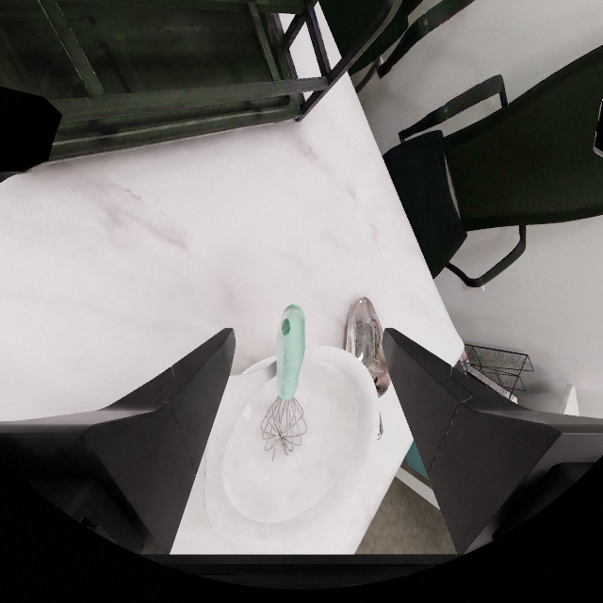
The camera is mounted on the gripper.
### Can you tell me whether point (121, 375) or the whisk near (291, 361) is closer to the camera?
The whisk near (291, 361)

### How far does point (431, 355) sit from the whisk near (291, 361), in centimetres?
Around 12.0 cm

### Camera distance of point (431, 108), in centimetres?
Around 104.6 cm

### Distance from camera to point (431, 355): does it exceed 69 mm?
Yes

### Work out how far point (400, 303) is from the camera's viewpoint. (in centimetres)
Around 54.3 cm

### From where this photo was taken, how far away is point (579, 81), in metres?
Around 0.677 m

